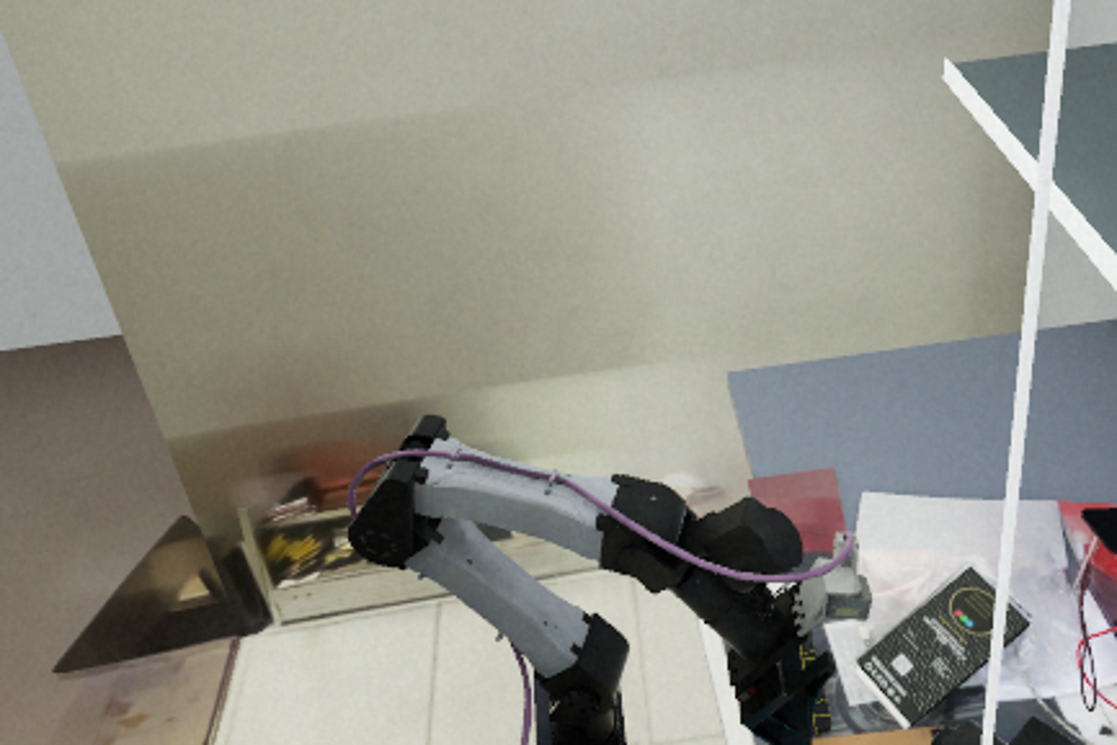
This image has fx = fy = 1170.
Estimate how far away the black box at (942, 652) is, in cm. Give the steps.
Physical size ≈ 9.1 cm
Opposite edges: (911, 614), (965, 680)
Size in pixels = sqrt((965 - 911)^2 + (680 - 614)^2) = 85 px
Distance from the camera = focal length * physical size / size in pixels = 1170 * 9.1 / 85 = 125.3 cm
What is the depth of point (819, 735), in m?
1.236
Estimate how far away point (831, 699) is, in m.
1.272
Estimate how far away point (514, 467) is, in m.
1.068
